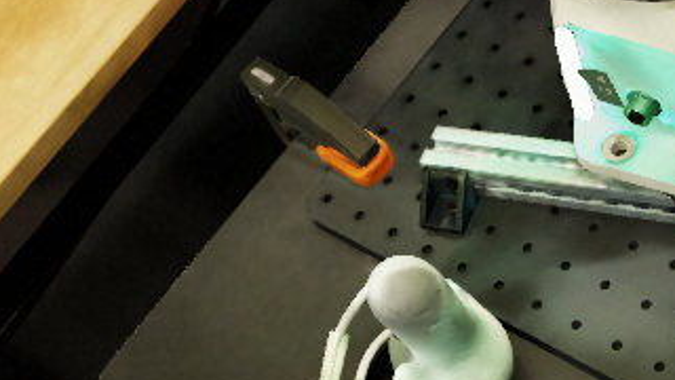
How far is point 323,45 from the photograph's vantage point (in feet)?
6.599

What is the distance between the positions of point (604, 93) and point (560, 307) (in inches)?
4.25

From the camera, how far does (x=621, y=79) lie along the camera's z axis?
724mm

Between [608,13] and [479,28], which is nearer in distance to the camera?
[608,13]

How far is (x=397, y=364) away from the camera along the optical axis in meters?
0.748

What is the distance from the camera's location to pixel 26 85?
1.024 m

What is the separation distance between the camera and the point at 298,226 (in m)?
0.872

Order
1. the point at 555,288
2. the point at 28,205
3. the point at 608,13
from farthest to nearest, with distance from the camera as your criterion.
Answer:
the point at 28,205 → the point at 555,288 → the point at 608,13

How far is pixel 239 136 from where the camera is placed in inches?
77.71

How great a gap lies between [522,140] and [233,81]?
4.138ft

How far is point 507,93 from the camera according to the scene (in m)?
0.860

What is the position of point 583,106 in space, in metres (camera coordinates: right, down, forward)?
(0.122, -0.041, 0.761)

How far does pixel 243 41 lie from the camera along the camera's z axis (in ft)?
6.797

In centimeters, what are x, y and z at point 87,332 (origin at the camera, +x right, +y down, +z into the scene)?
(-29.5, 16.8, 188.1)

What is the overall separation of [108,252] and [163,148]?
15.7 centimetres

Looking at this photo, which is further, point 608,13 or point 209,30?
point 209,30

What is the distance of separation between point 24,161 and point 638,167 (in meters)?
0.419

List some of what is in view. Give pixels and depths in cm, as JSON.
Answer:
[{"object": "controller", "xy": [429, 338], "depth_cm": 69.5}]
